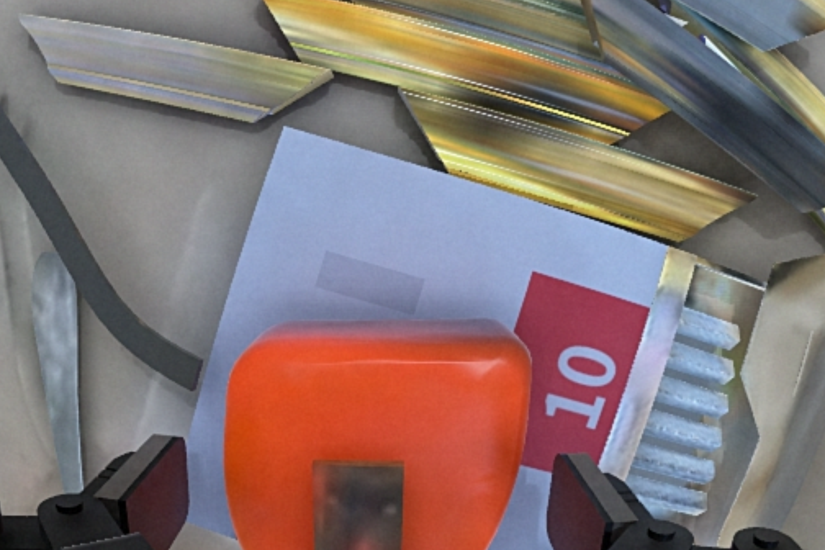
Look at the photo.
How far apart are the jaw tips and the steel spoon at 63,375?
That's about 12.0 centimeters.
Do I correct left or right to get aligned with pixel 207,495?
I'd say left.
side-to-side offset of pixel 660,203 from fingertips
9.0 centimeters right, roughly.
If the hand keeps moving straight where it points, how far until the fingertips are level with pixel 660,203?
4.9 centimeters ahead.
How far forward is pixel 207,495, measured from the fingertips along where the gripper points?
Close to 2.7 centimeters.
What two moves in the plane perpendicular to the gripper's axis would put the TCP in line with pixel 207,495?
Shift 4.9 centimeters left and 2.0 centimeters down.
